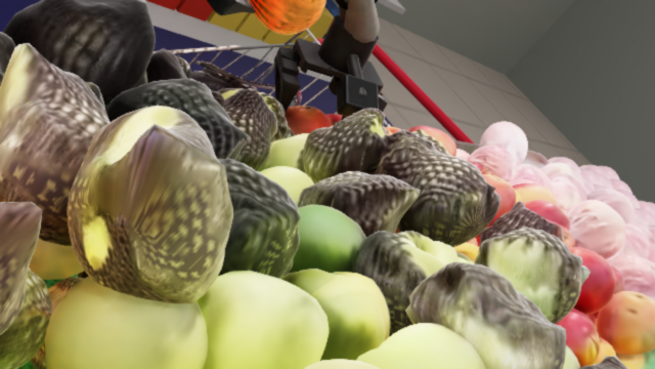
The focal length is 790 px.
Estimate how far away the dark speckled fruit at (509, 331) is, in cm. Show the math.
Actual span ≈ 10.0 cm
Edge pixels: (424, 279), (563, 365)
Span in pixels = sqrt((563 - 424)^2 + (365 - 279)^2) = 163 px
Distance = focal length * actual span / span in pixels = 790 * 10.0 / 163 = 48.5 cm
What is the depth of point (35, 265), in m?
0.442
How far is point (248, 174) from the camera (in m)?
0.504
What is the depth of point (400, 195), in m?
0.651
